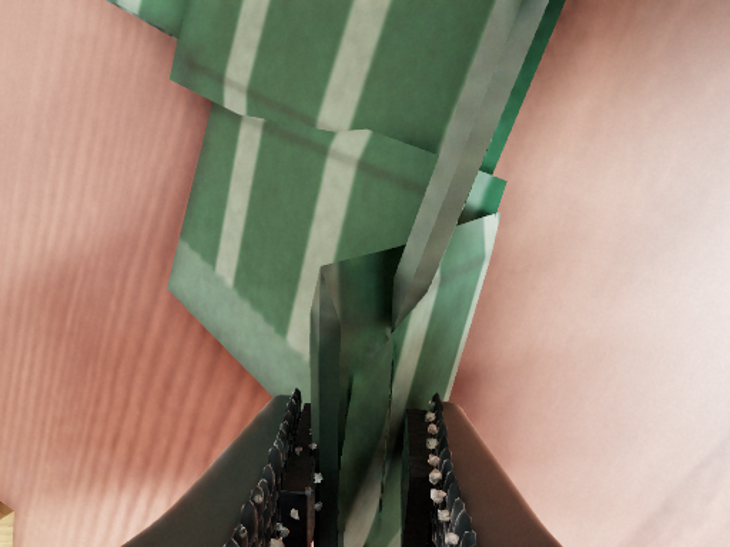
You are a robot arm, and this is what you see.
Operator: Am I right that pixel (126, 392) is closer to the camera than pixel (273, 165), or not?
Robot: No
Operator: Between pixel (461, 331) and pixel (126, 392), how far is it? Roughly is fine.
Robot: About 12 centimeters.
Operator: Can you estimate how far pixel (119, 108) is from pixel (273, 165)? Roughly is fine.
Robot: ~5 centimeters
